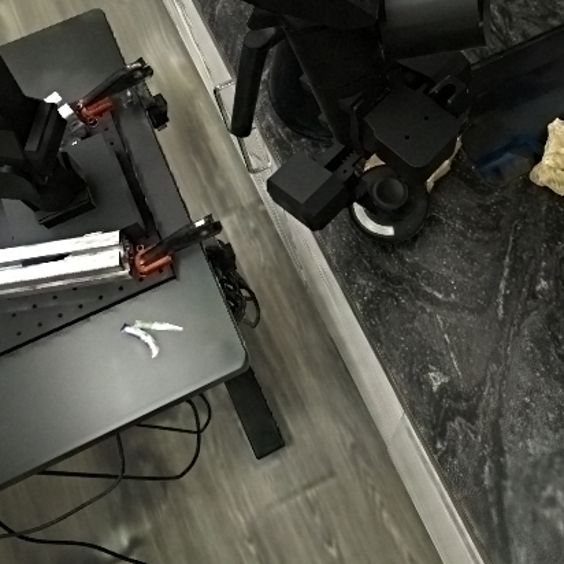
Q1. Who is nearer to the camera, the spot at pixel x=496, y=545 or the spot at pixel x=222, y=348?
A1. spot at pixel x=496, y=545

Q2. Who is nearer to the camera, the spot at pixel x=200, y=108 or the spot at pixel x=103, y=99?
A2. spot at pixel x=103, y=99

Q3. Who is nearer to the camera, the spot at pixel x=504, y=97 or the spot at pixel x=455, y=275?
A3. spot at pixel x=455, y=275

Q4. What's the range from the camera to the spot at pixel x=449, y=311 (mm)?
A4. 541

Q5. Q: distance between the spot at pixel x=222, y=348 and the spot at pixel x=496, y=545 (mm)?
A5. 360

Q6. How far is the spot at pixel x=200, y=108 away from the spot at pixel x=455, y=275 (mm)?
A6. 1329

